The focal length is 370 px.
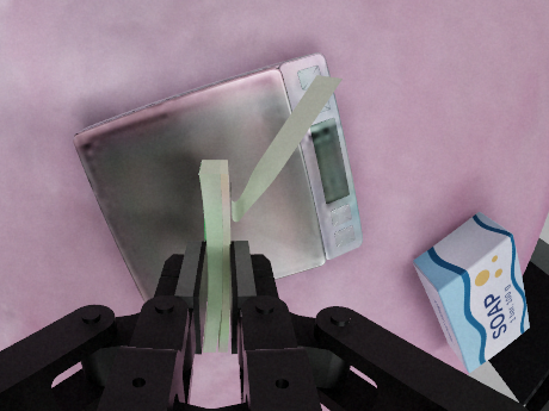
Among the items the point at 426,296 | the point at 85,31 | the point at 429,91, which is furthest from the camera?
the point at 426,296

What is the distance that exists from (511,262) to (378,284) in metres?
0.085

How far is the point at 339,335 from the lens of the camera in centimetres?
8.3

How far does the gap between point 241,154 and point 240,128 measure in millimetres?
12

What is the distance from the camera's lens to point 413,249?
8.65 inches

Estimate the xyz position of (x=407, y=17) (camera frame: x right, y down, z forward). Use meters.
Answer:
(0.073, -0.096, 0.170)

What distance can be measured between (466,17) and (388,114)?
77 millimetres

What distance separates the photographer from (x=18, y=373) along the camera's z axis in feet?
0.193

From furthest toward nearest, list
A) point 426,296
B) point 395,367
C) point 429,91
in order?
point 426,296
point 429,91
point 395,367

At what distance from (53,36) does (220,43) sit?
0.087 m

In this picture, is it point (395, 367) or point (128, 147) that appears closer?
point (395, 367)

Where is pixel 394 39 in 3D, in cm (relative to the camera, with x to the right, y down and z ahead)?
(6.4, -8.4, 17.3)

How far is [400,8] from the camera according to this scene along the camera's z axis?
0.550 feet

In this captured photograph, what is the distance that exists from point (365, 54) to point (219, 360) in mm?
207

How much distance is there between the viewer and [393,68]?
0.586ft

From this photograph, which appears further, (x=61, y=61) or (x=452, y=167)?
(x=452, y=167)

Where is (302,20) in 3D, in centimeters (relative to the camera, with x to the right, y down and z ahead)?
(1.6, -8.9, 16.5)

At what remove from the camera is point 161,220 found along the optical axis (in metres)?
0.172

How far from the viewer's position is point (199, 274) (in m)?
0.107

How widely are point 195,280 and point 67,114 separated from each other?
0.123 m

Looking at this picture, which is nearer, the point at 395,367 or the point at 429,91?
the point at 395,367

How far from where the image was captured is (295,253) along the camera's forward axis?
0.187 meters

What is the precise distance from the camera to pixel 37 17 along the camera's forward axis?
144mm
